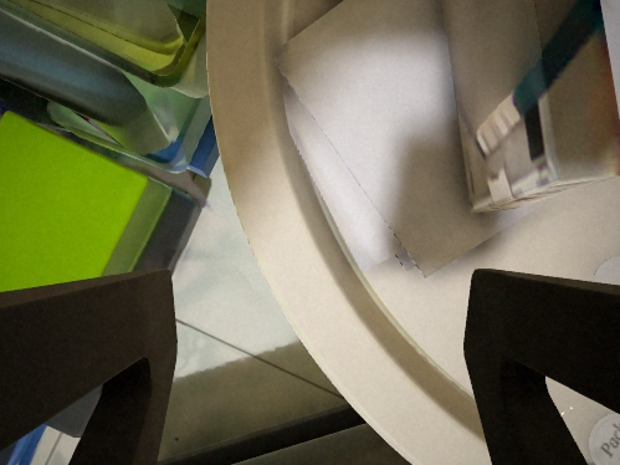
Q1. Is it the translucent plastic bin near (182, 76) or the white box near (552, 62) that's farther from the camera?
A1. the translucent plastic bin

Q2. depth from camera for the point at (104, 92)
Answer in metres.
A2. around 0.269 meters

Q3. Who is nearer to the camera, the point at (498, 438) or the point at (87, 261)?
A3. the point at (498, 438)

